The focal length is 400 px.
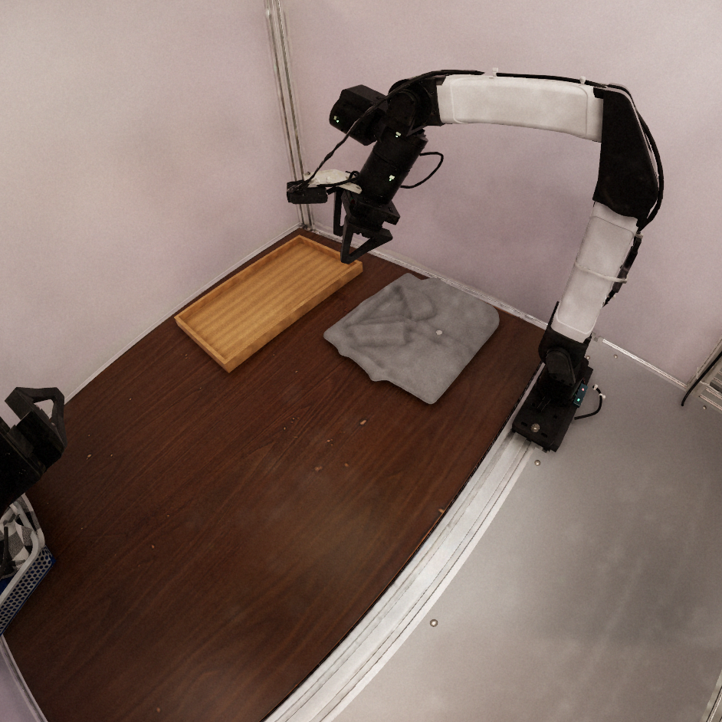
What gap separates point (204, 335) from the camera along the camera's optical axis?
0.756 m

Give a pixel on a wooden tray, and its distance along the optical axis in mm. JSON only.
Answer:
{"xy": [290, 243], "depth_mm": 923}

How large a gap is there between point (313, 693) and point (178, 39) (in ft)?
3.564

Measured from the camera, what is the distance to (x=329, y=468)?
56.3 cm

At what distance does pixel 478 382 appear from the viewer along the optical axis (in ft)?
2.111

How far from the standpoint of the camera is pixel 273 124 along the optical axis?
822mm

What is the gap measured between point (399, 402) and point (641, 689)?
1.900ft

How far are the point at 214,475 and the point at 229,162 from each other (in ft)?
2.209

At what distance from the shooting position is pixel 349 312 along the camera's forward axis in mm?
754

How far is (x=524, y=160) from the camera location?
22.92 inches

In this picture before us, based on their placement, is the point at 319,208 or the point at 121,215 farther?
the point at 319,208

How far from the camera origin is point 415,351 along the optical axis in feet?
2.193

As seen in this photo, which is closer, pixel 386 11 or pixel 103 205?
pixel 386 11

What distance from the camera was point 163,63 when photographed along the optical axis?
0.540m

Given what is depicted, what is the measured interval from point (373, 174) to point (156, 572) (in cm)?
62.6

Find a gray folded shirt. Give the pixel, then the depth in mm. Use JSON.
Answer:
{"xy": [404, 354], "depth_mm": 665}

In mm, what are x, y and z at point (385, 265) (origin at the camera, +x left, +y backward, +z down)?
(-54, -871, -215)

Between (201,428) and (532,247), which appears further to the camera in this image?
(532,247)

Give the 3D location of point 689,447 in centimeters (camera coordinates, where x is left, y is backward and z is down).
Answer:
(-57.1, -51.0, 15.0)
